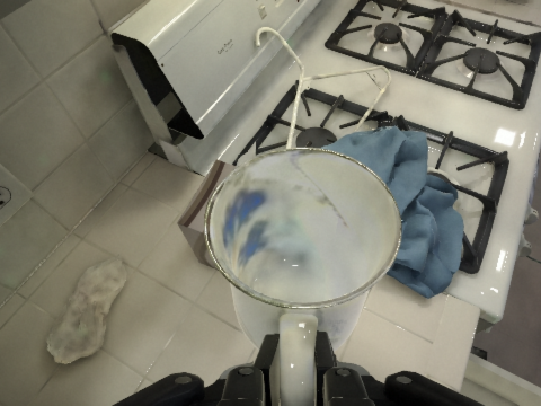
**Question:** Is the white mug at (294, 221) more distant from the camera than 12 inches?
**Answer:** No.

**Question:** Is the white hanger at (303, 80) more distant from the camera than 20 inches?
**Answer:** Yes.

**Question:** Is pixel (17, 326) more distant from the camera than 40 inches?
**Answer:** No.

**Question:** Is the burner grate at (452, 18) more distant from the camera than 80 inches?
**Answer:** No.

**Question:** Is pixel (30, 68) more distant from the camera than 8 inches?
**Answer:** Yes.

